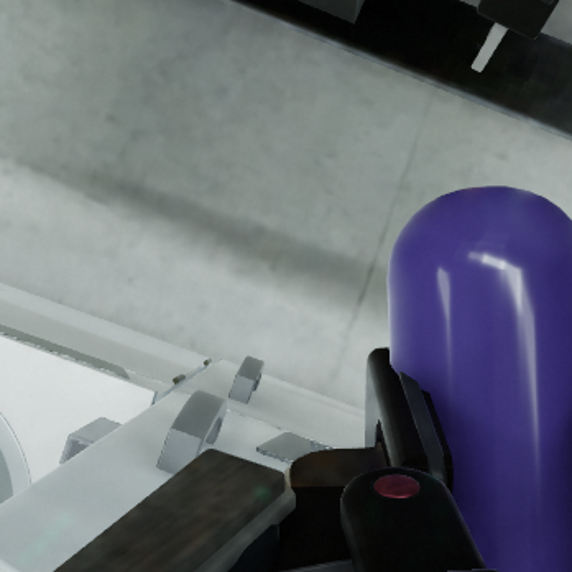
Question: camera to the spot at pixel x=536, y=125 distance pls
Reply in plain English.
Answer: That's 110.3 cm.

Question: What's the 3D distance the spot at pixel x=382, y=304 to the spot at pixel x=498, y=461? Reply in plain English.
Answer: 96.2 cm

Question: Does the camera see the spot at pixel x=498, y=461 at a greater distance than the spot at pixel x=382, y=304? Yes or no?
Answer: no

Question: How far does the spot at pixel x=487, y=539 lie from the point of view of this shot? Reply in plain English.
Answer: About 15.2 cm from the camera.

